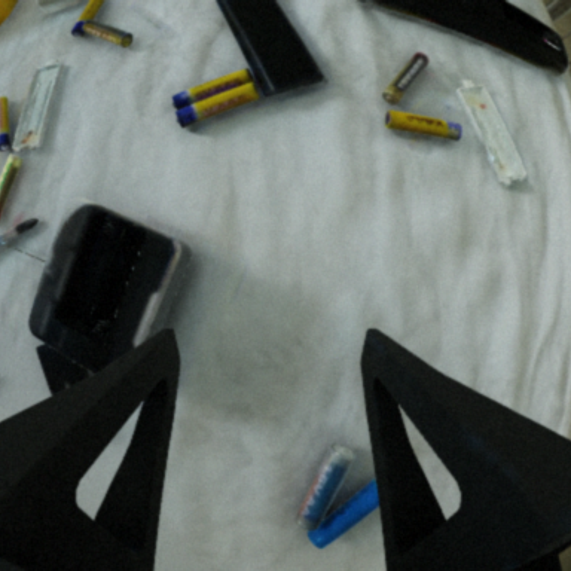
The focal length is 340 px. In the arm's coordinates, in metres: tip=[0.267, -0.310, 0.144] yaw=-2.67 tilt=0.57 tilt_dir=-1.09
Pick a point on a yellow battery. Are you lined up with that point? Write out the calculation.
Yellow battery: pixel (393, 122)
Spot straight below the gripper: (272, 325)
Error right in the image ~ 0.062 m
Error up in the image ~ 0.102 m
Image right, in the arm's axes = (cos(yaw), sin(yaw)) = (cos(-2.67), sin(-2.67)) = (-0.891, -0.454)
Image up, in the arm's axes = (-sin(yaw), cos(yaw)) = (0.454, -0.891)
Move = error right * image right + error up * image up = 0.062 * (-0.891, -0.454) + 0.102 * (0.454, -0.891) = (-0.009, -0.119) m
New position = tip + move = (0.267, -0.310) + (-0.009, -0.119) = (0.258, -0.429) m
Length of the move = sqrt((-0.009)**2 + (-0.119)**2) = 0.119 m
Lined up (within 0.02 m)? 0.119 >= 0.02, so no
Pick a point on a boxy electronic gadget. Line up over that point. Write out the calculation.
Boxy electronic gadget: pixel (94, 271)
Spot straight below the gripper: (272, 325)
Error right in the image ~ -0.084 m
Error up in the image ~ 0.026 m
Image right, in the arm's axes = (cos(yaw), sin(yaw)) = (cos(-2.67), sin(-2.67)) = (-0.891, -0.454)
Image up, in the arm's axes = (-sin(yaw), cos(yaw)) = (0.454, -0.891)
Move = error right * image right + error up * image up = -0.084 * (-0.891, -0.454) + 0.026 * (0.454, -0.891) = (0.087, 0.015) m
New position = tip + move = (0.267, -0.310) + (0.087, 0.015) = (0.354, -0.295) m
Length of the move = sqrt(0.087**2 + 0.015**2) = 0.088 m
Lined up before the move (within 0.02 m)? 0.088 >= 0.02, so no
